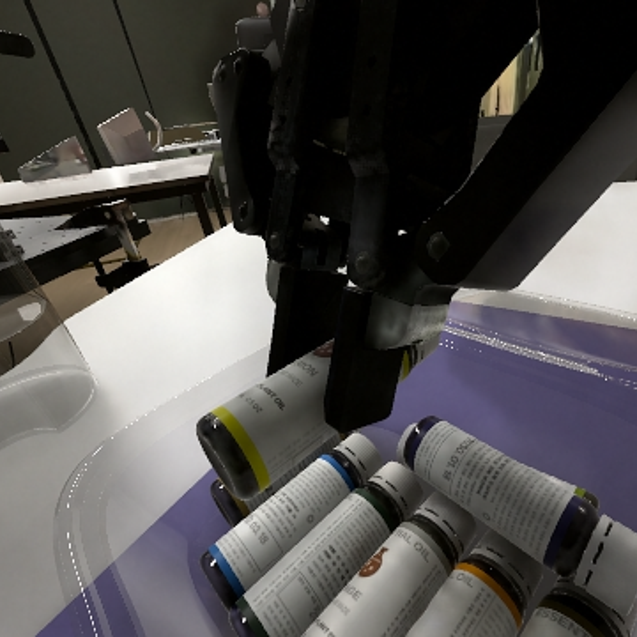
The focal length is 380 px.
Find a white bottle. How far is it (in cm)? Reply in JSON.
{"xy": [237, 453], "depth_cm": 8.5}
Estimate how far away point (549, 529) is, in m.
0.112
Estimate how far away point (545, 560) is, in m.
0.113
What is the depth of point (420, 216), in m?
0.098
